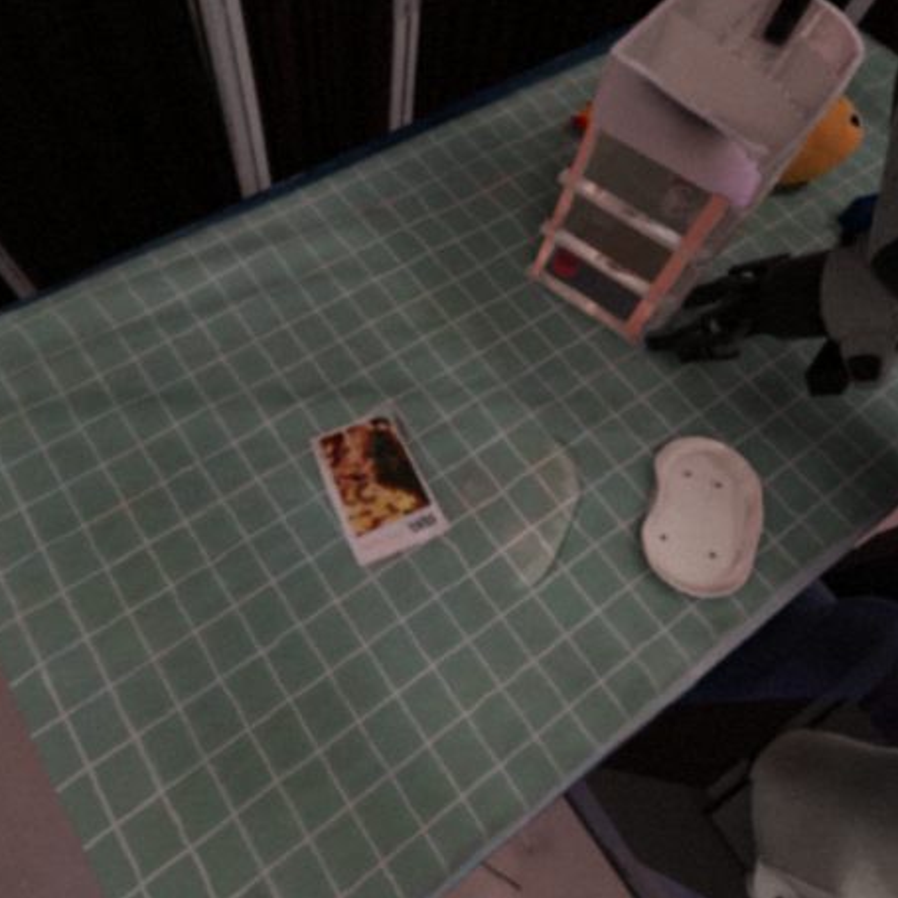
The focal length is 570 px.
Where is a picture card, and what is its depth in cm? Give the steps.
Pixel: (360, 484)
Edges: (350, 422), (405, 548)
Span in pixels = sqrt((405 - 350)^2 + (548 - 422)^2) = 137 px
Real span: about 14.2 cm
Depth = focal length * real span / span in pixels = 570 * 14.2 / 137 = 59.1 cm
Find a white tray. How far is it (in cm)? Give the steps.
Pixel: (691, 535)
Edges: (647, 507), (761, 528)
Span in pixels = sqrt((761 - 647)^2 + (528 - 507)^2) = 116 px
Real span: about 11.0 cm
Depth = focal length * real span / span in pixels = 570 * 11.0 / 116 = 54.1 cm
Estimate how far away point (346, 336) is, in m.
0.62
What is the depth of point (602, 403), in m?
0.61
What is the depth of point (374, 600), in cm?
51.9
